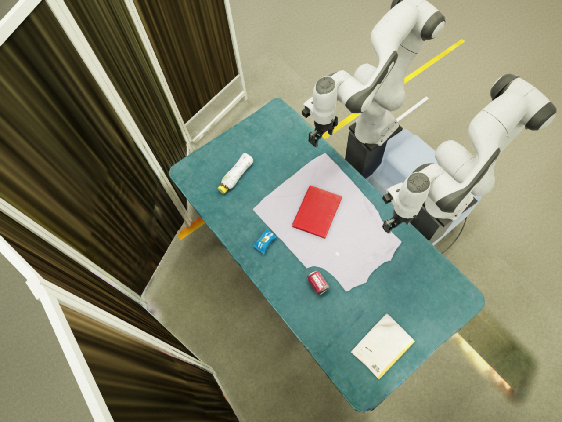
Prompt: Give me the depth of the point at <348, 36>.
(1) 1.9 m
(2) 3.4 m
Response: (2)

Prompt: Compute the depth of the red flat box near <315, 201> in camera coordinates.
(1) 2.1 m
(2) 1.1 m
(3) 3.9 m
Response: (1)

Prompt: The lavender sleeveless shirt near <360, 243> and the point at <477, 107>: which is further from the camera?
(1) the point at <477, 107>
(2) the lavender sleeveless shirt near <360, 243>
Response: (1)

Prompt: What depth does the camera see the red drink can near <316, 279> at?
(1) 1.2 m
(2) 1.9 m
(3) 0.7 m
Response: (2)

